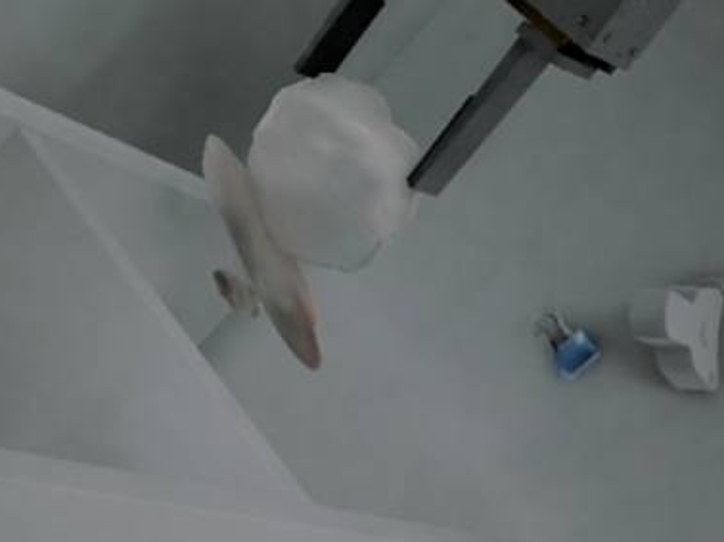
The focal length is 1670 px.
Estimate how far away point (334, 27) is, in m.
0.82
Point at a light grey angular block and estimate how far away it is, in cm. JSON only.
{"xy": [678, 313], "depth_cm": 82.8}
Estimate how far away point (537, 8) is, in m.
0.75
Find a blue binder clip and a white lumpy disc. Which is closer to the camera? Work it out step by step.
Blue binder clip: at (567, 368), depth ≈ 91.1 cm
White lumpy disc: at (315, 217), depth ≈ 80.5 cm
Depths: 80.5 < 91.1
Closer to the camera: white lumpy disc
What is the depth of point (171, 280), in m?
0.98
